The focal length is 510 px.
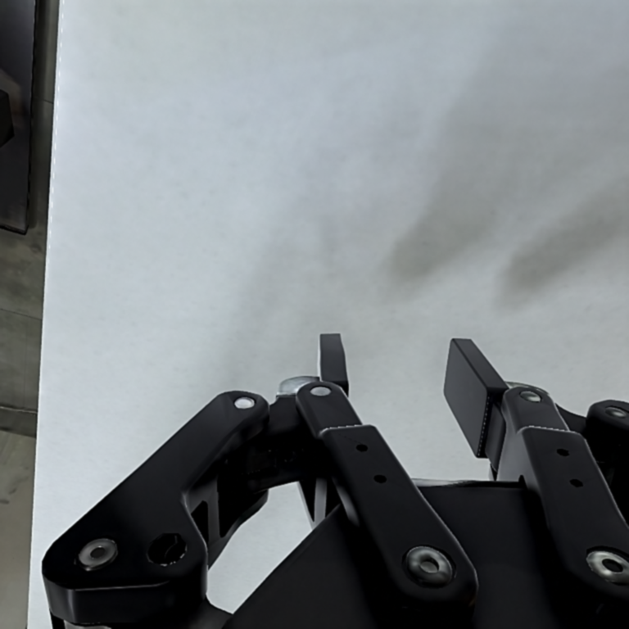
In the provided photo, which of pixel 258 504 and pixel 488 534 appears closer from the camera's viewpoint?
pixel 488 534

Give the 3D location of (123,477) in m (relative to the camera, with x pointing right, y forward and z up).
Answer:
(-0.102, 0.270, -0.087)

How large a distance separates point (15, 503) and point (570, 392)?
1514 millimetres

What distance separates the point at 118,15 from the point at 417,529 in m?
0.140

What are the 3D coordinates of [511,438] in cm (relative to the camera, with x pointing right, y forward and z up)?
(4.3, 11.1, -2.7)

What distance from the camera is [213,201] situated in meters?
0.166

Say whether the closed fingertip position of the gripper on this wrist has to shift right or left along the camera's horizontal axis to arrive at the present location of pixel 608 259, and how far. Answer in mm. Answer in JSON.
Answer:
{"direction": "right", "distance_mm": 79}

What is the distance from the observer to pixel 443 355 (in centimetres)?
21.0

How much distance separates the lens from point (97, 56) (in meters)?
0.138

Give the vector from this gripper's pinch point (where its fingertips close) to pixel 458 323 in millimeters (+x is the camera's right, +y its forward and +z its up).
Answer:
(31, 29, 12)

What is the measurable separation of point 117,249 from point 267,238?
0.174 ft

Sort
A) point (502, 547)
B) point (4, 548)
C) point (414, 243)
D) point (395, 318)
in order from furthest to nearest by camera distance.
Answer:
point (4, 548), point (395, 318), point (414, 243), point (502, 547)

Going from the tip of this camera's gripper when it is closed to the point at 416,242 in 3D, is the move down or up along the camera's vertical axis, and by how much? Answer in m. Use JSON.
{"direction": "up", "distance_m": 0.041}

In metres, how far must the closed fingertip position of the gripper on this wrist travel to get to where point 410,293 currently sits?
0.032

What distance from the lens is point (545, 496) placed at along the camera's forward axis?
8.3cm

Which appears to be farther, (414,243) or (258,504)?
(414,243)

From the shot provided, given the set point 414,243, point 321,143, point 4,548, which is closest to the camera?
point 321,143

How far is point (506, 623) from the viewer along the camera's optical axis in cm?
6.8

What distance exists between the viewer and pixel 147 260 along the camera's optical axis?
181 mm

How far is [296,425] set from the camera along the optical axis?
0.116 m

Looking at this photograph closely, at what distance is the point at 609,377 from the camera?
8.56 inches

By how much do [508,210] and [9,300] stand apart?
4.605ft

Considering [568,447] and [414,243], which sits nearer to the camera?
[568,447]

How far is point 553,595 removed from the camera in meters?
0.073

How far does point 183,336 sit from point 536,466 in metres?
0.147

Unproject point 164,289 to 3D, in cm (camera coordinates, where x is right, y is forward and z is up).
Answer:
(-5.6, 18.9, 0.9)

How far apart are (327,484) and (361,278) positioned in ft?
0.330
